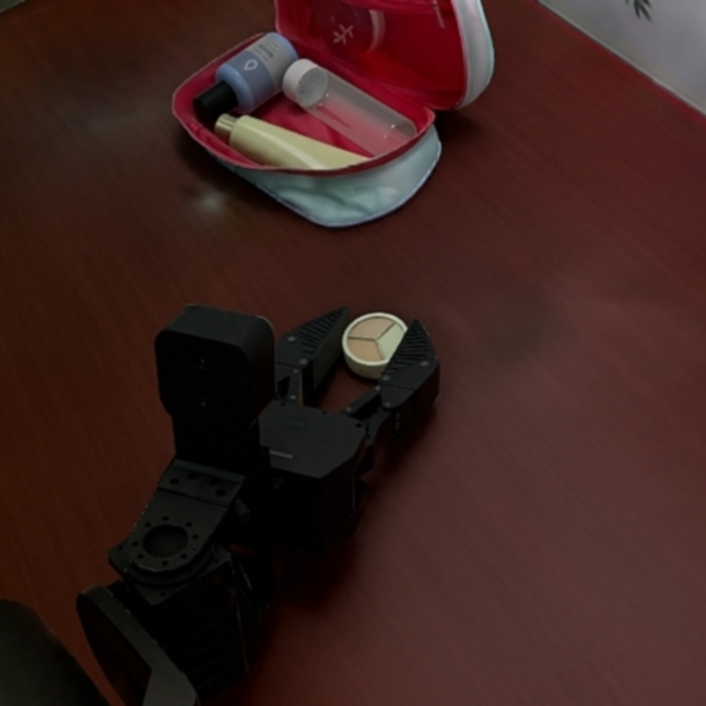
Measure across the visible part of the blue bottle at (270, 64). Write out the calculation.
Actual size ≈ 6.4 cm
Edges: (232, 90), (294, 49)
Apparent size = √((294 - 232)² + (90 - 49)²) = 74 px
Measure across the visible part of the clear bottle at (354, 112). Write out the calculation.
Actual size ≈ 3.6 cm
Edges: (342, 133), (366, 93)
Apparent size = √((366 - 342)² + (133 - 93)²) = 47 px
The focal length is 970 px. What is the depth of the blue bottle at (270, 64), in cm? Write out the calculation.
Depth = focal length × actual size / apparent size = 970 × 6.4 / 74 = 83.9 cm
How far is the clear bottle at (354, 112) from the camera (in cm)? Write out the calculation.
Depth = focal length × actual size / apparent size = 970 × 3.6 / 47 = 74.3 cm
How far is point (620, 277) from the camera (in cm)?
65.8
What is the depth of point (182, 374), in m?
0.442
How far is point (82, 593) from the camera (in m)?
0.443
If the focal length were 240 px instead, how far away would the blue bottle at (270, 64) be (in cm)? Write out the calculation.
Depth = focal length × actual size / apparent size = 240 × 6.4 / 74 = 20.8 cm
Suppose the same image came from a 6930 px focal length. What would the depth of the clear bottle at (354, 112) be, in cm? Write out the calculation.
Depth = focal length × actual size / apparent size = 6930 × 3.6 / 47 = 530.8 cm
